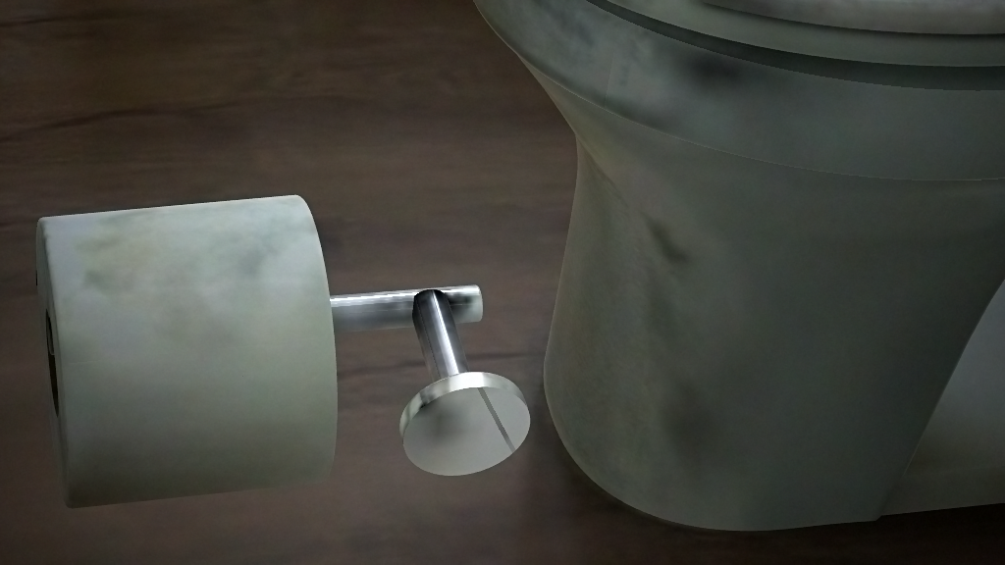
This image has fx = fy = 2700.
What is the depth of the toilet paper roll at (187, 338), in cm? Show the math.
Physical span ≈ 11.3 cm
Opposite edges: (174, 206), (203, 494)
Span in pixels = √((203 − 174)² + (494 − 206)²) = 289 px
Distance from the camera = focal length × physical span ÷ span in pixels = 2700 × 11.3 ÷ 289 = 105.6 cm
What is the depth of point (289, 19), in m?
2.008
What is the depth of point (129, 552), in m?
1.627
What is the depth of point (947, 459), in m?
1.708
